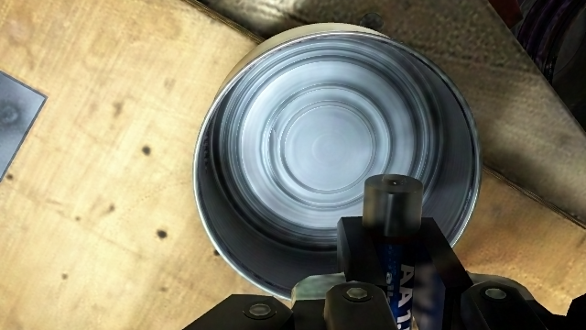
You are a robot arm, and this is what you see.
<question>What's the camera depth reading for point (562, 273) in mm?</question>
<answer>252</answer>
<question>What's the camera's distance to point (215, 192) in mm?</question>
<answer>225</answer>
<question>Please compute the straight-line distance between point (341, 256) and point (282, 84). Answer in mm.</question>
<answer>82</answer>
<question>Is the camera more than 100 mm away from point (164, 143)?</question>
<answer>Yes</answer>
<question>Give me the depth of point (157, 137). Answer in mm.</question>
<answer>228</answer>
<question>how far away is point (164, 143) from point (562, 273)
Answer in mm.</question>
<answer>154</answer>
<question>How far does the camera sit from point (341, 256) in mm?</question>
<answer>157</answer>
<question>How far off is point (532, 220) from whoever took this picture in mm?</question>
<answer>245</answer>
